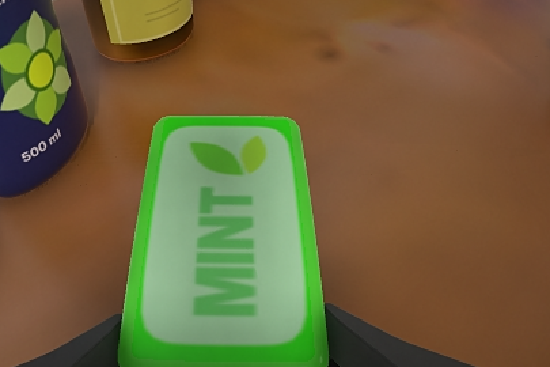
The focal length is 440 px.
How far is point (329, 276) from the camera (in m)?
0.184
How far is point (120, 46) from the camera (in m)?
0.268
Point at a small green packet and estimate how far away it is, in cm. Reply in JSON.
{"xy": [213, 258], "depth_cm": 10.5}
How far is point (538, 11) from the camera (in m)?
0.330
